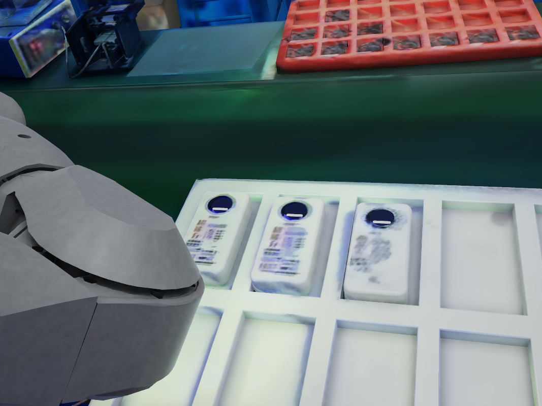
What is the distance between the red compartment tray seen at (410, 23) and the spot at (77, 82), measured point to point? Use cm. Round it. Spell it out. Seventy-one centimetres.
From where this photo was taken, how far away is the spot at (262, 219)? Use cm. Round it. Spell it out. Seventy-seven centimetres.
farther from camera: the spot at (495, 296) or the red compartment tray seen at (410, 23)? The red compartment tray seen at (410, 23).
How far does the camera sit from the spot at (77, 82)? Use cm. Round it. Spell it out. One hundred twenty-three centimetres.
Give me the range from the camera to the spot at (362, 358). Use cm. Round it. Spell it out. Sixty-one centimetres.
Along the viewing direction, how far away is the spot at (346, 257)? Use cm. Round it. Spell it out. Seventy centimetres.
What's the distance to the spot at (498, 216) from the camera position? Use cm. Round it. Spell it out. Seventy-three centimetres.
